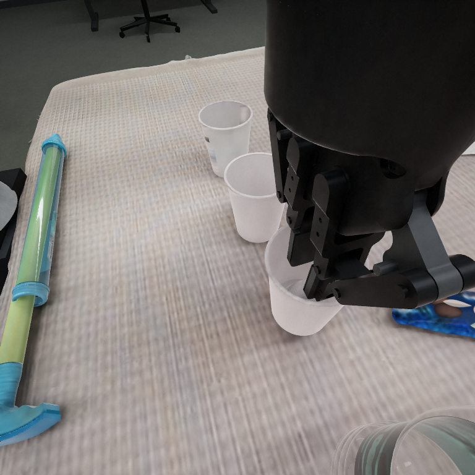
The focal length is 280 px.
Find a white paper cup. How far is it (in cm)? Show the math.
Pixel: (218, 117)
Opposite edges: (205, 143), (249, 130)
Span in the image = sqrt((249 - 205)**2 + (143 - 130)**2) = 46 px
Real span ~ 5.8 cm
Distance from the camera = focal length * real span / span in the image = 280 * 5.8 / 46 = 35.3 cm
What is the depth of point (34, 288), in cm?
26.7
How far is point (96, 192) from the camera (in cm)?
38.9
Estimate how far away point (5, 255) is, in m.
0.330
